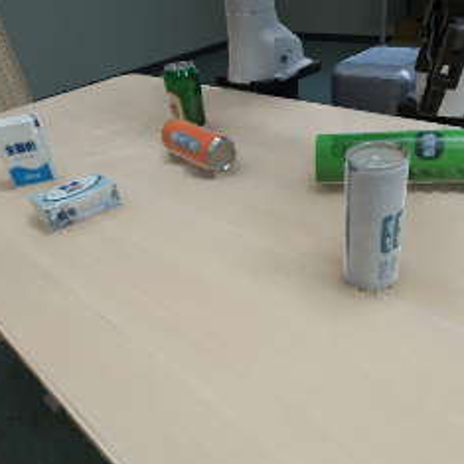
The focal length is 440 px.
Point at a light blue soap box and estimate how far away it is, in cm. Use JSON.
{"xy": [72, 202], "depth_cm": 58.7}
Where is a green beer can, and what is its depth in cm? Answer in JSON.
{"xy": [176, 87], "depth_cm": 79.0}
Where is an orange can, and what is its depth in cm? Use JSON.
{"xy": [204, 143], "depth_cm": 65.4}
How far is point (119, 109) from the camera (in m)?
1.02
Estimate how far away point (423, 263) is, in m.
0.46
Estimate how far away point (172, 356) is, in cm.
39.0
